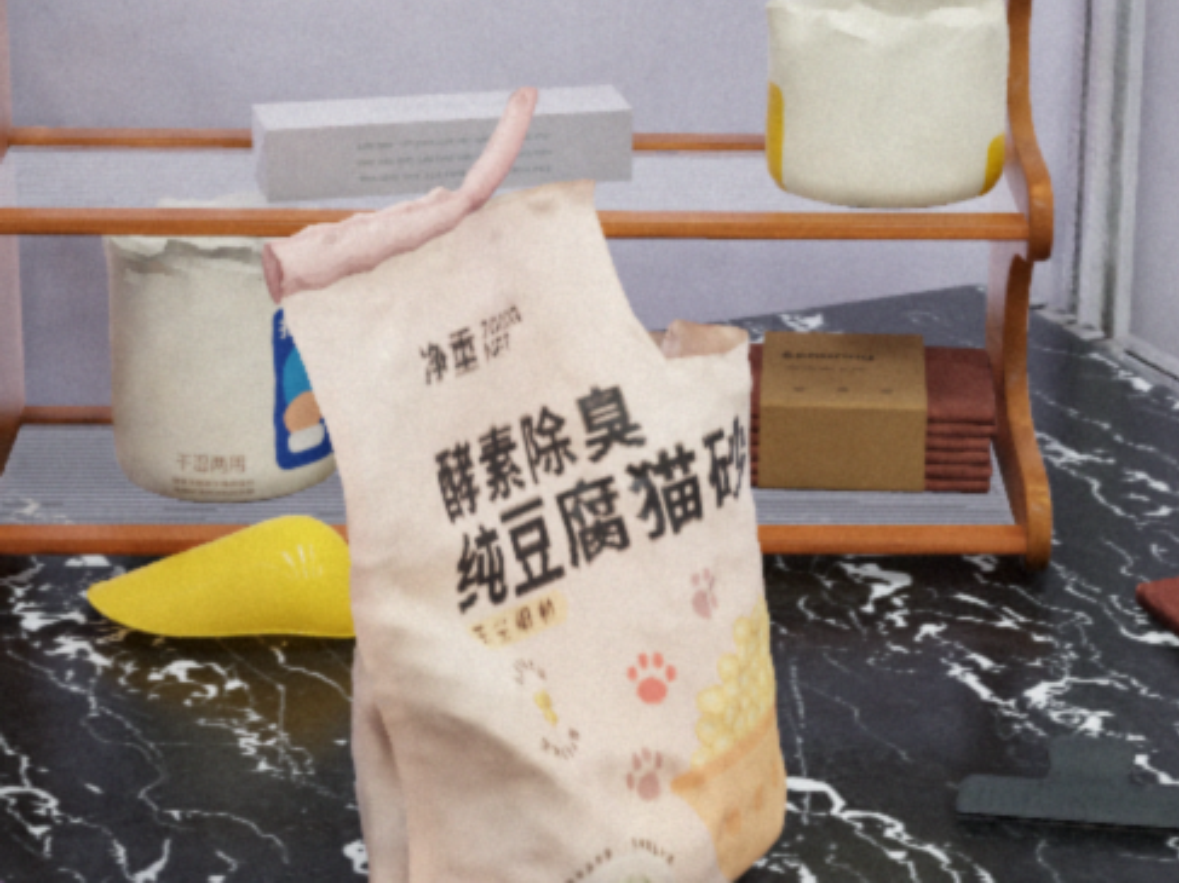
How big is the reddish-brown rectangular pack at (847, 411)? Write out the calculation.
True size ≈ 7.7 cm
Edges: (760, 410), (926, 413)
Size in pixels = sqrt((926 - 760)^2 + (413 - 410)^2) = 166 px
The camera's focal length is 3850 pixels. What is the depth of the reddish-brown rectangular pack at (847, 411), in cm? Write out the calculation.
Depth = focal length * true size / size in pixels = 3850 * 7.7 / 166 = 178.6 cm
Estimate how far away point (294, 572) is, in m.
1.64
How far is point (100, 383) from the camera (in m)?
1.94
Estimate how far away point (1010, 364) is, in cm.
182.6
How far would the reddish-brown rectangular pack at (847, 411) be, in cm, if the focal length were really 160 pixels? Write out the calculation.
Depth = focal length * true size / size in pixels = 160 * 7.7 / 166 = 7.4 cm
